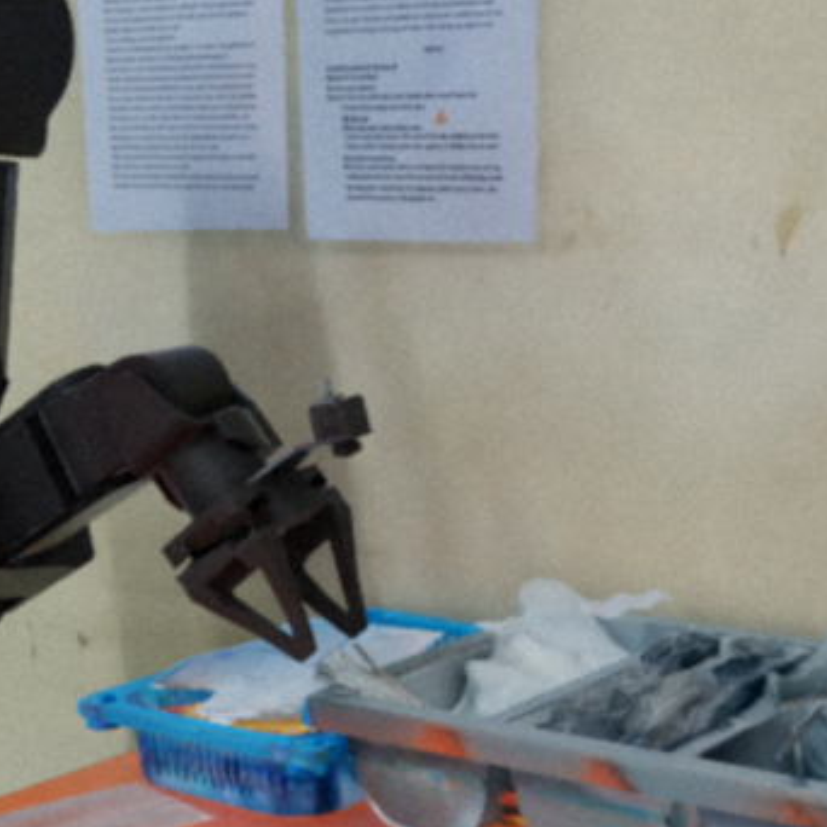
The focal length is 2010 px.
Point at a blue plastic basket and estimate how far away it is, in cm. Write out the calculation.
Position in the image: (276, 777)
Edge pixels: (79, 698), (359, 800)
Size in the image = √((359 − 79)² + (800 − 698)²) = 298 px
Physical size ≈ 19.7 cm
Distance = focal length × physical size / size in the image = 2010 × 19.7 / 298 = 132.9 cm
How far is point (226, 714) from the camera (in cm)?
125.9
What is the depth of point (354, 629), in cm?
122.3
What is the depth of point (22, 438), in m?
1.249
